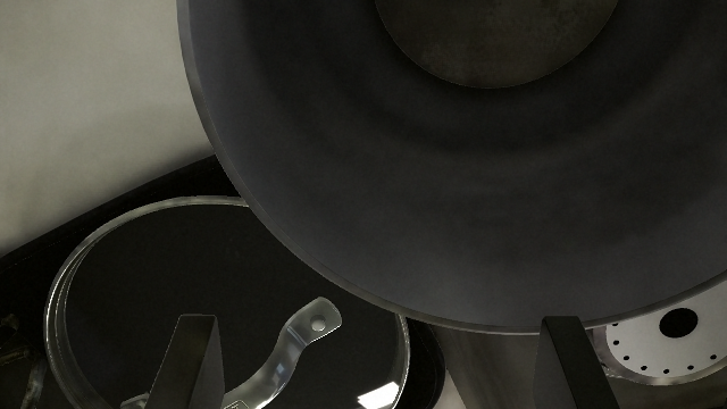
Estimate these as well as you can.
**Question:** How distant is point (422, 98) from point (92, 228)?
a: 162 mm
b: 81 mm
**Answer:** a

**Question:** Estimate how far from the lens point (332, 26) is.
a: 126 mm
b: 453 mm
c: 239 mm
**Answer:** c

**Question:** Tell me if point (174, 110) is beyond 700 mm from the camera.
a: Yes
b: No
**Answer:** b

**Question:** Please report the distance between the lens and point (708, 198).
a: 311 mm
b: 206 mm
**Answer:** b

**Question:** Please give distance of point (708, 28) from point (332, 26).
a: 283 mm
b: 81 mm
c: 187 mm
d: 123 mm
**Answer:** d

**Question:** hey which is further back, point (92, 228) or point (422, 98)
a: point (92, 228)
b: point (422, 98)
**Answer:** a

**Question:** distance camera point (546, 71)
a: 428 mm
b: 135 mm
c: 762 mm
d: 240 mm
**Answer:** d

